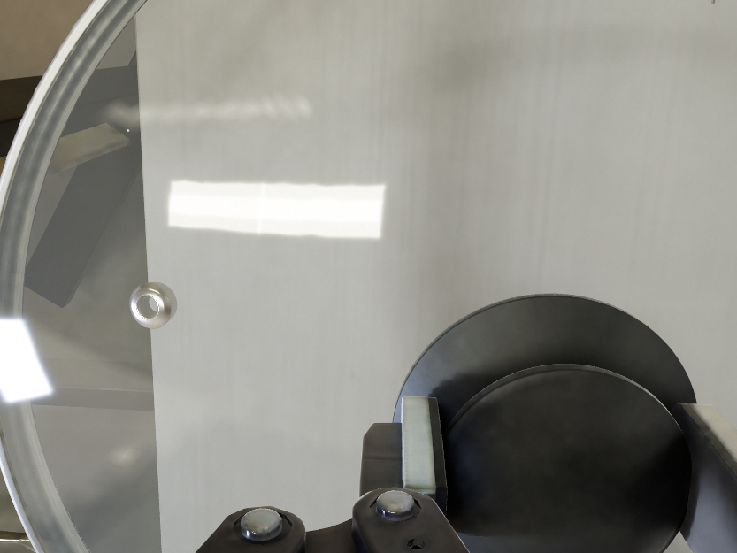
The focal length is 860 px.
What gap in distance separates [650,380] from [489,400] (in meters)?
0.035

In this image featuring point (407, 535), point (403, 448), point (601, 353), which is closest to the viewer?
point (407, 535)

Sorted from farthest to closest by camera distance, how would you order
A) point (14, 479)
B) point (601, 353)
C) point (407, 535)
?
point (14, 479), point (601, 353), point (407, 535)

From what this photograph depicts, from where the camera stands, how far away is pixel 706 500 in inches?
5.64

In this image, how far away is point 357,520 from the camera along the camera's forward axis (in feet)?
0.379

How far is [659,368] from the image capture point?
0.162m

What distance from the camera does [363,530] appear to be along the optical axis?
0.113 m

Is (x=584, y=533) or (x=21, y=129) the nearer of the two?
(x=584, y=533)

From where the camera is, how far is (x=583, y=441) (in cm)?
14.2

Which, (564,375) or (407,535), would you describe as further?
(564,375)

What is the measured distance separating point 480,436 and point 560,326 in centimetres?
2.8

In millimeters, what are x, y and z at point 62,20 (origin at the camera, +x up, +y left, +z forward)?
(338, 405, 1133)

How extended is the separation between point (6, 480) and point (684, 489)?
14.9 cm

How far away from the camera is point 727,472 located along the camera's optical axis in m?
0.135

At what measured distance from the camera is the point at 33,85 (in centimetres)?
75.3

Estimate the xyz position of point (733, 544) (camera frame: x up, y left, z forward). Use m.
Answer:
(-0.041, -0.056, 0.132)

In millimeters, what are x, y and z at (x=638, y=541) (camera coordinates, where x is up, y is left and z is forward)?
(-46, -46, 147)

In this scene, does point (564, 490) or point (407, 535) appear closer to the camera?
point (407, 535)

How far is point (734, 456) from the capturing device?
138mm

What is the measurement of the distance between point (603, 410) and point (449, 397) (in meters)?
0.031

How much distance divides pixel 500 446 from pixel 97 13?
11.3 cm

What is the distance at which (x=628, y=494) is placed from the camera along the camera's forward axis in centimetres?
14.3

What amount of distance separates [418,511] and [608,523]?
4.3cm
